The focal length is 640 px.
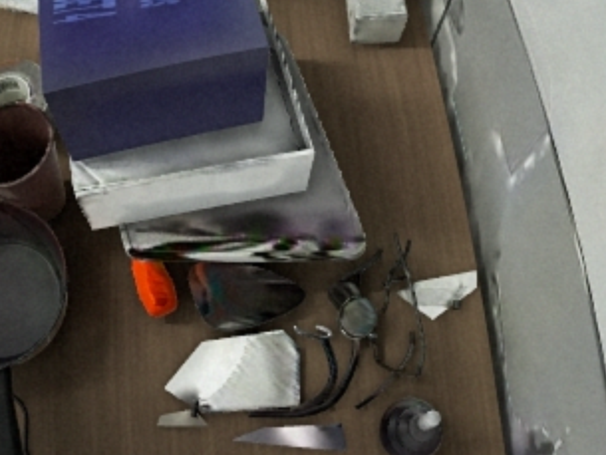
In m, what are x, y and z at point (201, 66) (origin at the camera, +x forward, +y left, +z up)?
(0.465, 0.076, 0.121)

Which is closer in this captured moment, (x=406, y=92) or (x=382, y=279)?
(x=382, y=279)

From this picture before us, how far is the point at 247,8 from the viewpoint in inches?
18.81

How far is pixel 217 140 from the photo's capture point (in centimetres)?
56.8

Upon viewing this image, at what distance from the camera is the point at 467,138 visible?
73.2 centimetres

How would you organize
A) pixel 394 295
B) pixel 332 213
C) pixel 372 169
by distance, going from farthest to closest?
pixel 372 169
pixel 394 295
pixel 332 213

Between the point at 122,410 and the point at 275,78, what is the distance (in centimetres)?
35.8

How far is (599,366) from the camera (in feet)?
1.515

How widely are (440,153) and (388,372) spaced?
10.43 inches

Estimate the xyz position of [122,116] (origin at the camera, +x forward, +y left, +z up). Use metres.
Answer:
(0.493, 0.145, 0.089)

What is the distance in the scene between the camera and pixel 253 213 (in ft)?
2.013

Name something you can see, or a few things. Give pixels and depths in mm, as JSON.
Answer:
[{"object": "purple box", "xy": [150, 76], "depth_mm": 457}, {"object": "dark red cup", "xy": [6, 167], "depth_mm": 622}]

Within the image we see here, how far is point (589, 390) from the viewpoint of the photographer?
0.476 m

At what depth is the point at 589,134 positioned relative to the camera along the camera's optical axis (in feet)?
1.525

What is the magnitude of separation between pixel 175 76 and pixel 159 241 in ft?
0.594

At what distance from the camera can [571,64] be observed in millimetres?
482

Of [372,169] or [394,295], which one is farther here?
[372,169]

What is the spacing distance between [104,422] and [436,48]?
616 millimetres
